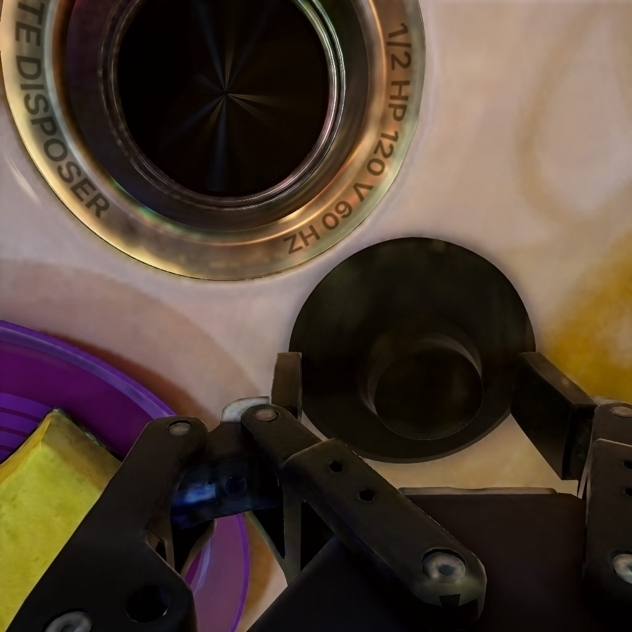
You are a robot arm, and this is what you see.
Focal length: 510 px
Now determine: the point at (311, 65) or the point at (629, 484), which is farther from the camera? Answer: the point at (311, 65)
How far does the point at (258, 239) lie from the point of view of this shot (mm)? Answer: ~162 millimetres
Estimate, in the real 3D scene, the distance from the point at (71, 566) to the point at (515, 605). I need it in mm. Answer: ~64 millimetres
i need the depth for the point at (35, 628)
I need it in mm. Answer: ~65 millimetres
